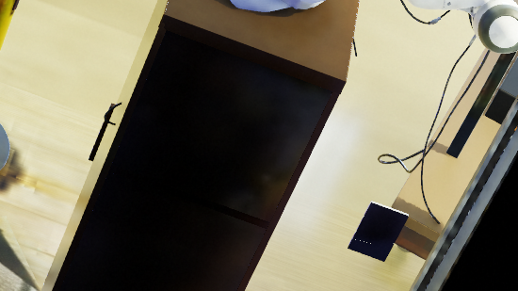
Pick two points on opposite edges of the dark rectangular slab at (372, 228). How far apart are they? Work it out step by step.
Actual span ≈ 8.0 cm
Edge pixels: (359, 222), (395, 240)
Span in the image = √((395 - 359)² + (240 - 222)²) = 40 px
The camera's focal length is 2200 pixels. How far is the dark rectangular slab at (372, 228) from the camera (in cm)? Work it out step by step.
Depth = focal length · actual span / span in the image = 2200 · 8.0 / 40 = 440.0 cm
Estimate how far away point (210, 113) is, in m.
4.224
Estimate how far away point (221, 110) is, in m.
4.216
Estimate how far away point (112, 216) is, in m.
4.420
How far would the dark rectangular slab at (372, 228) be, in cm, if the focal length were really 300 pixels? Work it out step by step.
Depth = focal length · actual span / span in the image = 300 · 8.0 / 40 = 60.0 cm
